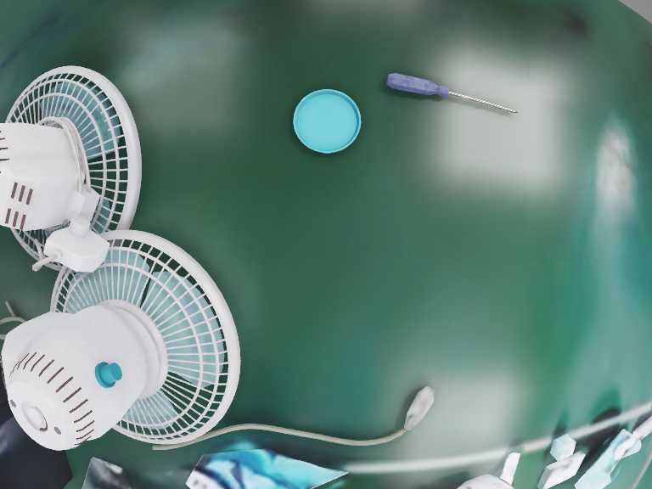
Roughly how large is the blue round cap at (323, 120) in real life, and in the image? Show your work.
True span: about 5.9 cm
Endpoints: (293, 120), (360, 120)
Span in pixels = 360 - 293 = 67 px
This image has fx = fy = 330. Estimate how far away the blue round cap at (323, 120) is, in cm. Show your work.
Depth = focal length * true span / span in pixels = 330 * 5.9 / 67 = 29.1 cm
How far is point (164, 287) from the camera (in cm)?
25.2
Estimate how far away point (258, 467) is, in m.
0.298
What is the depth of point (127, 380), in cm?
20.5
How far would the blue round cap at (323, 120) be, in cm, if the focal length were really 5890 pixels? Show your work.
Depth = focal length * true span / span in pixels = 5890 * 5.9 / 67 = 518.7 cm
